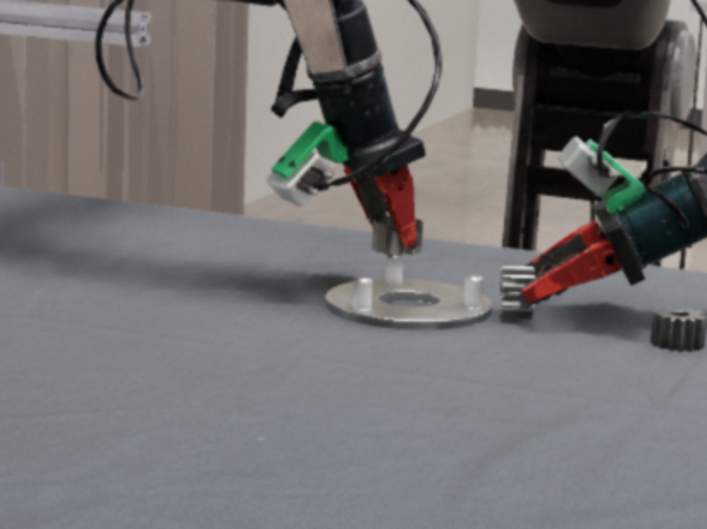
Which is closest to the camera between the spot at pixel (463,407) and the silver carrier plate at pixel (370,310)? Answer in a sentence.
=> The spot at pixel (463,407) sits closer.
From the camera, how far is the gear at pixel (393,244)? Answer in a sentence.
=> It's 163 centimeters away.
how far apart the spot at pixel (241,390) and the silver carrier plate at pixel (370,310)
Answer in a sentence.
=> It's about 23 centimeters.
What's the depth to the spot at pixel (682,500)? Tell me briefly.
=> About 118 centimeters.
Could you figure out which of the spot at pixel (700,519) and the spot at pixel (590,74) is farther away? Tell me briefly.
=> Looks like the spot at pixel (590,74).
How far is the spot at pixel (241,390) from where the picture was taken? Tell me briefly.
=> Close to 137 centimeters.
Tell me the distance between the camera and the spot at pixel (28,212). Tell me briefly.
=> Around 191 centimeters.
